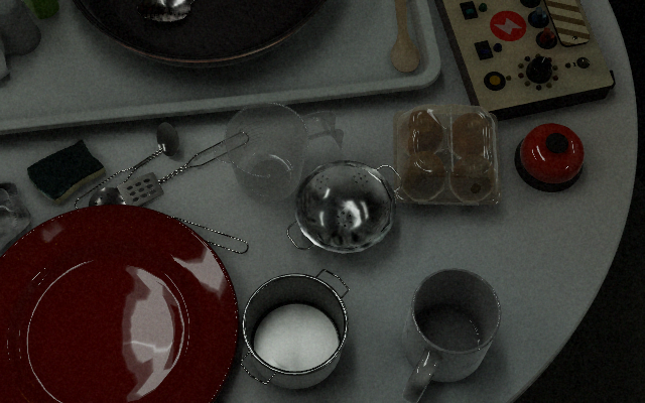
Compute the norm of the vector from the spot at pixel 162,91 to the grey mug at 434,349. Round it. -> 0.42 m
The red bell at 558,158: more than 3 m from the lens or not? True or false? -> false
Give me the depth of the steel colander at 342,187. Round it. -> 1.08 m
